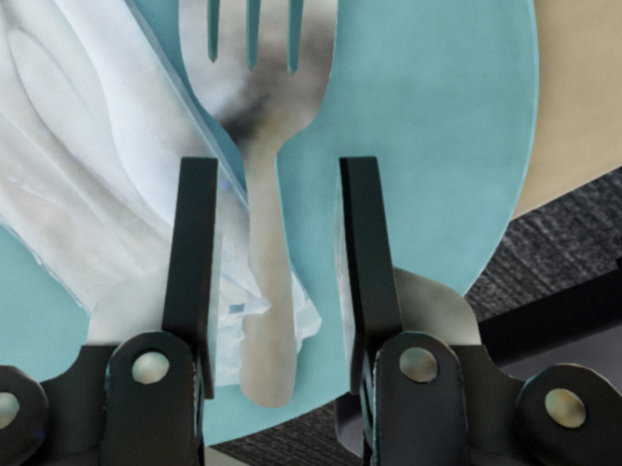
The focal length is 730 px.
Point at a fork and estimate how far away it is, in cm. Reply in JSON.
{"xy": [250, 104], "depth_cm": 11.6}
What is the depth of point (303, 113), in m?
0.115
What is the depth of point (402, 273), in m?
0.116
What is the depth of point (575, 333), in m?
0.240
